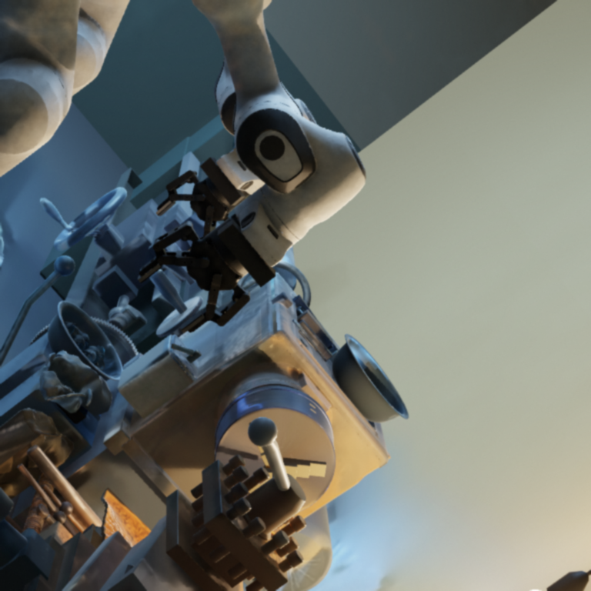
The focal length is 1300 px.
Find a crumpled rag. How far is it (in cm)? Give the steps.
Location: (65, 369)
Opposite edges: (64, 409), (87, 366)
Apparent size = √((87 - 64)² + (409 - 366)²) = 49 px
Physical size ≈ 9.8 cm
Depth = focal length × physical size / apparent size = 1300 × 9.8 / 49 = 260.0 cm
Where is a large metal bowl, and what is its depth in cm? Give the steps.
Location: (371, 396)
Opposite edges: (338, 350), (393, 419)
Apparent size = √((393 - 338)² + (419 - 350)²) = 88 px
Physical size ≈ 16.9 cm
Depth = focal length × physical size / apparent size = 1300 × 16.9 / 88 = 249.7 cm
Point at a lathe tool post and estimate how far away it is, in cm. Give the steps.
Location: (205, 542)
Opposite edges: (166, 522), (306, 522)
Apparent size = 306 - 166 = 140 px
Physical size ≈ 19.0 cm
Depth = focal length × physical size / apparent size = 1300 × 19.0 / 140 = 176.4 cm
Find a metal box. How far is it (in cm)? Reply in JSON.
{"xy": [174, 368], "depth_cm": 240.9}
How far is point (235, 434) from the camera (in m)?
2.22
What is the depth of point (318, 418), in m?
2.24
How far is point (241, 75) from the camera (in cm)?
176.3
